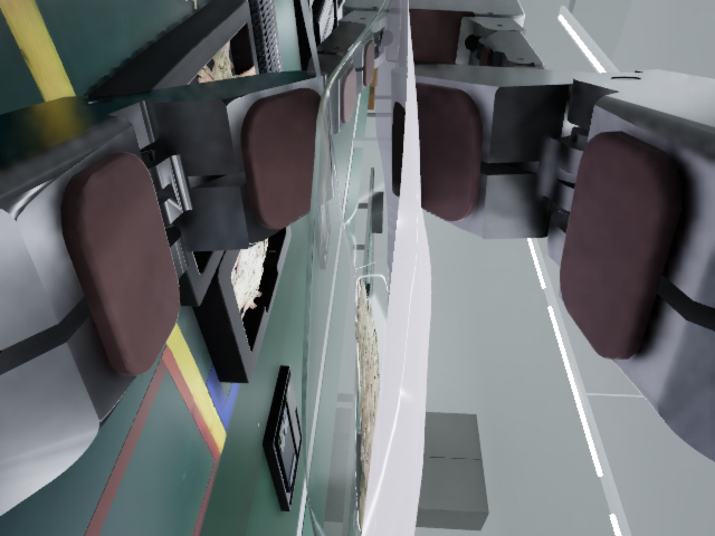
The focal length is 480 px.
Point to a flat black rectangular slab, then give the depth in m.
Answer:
(280, 385), 0.632 m

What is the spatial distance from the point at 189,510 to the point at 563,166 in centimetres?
35.9

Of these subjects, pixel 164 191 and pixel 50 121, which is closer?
pixel 50 121

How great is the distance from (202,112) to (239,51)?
32.3 centimetres

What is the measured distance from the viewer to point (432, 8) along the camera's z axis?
0.401 m

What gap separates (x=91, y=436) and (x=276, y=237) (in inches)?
18.56

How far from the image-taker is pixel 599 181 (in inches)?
2.61

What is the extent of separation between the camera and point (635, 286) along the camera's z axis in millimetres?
59

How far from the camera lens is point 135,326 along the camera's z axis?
0.066 metres

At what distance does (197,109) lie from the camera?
9.4 cm

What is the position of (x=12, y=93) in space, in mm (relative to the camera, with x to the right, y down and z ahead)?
(-126, -64, 174)

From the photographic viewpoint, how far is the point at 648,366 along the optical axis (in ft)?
0.200

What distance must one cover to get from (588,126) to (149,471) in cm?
29.8

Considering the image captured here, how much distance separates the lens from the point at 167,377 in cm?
30.5

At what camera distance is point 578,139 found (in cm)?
9.4

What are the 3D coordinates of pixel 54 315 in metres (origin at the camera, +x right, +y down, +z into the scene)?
(-0.034, 0.005, 0.053)

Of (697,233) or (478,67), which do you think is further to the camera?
(478,67)

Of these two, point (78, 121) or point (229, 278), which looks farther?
point (229, 278)
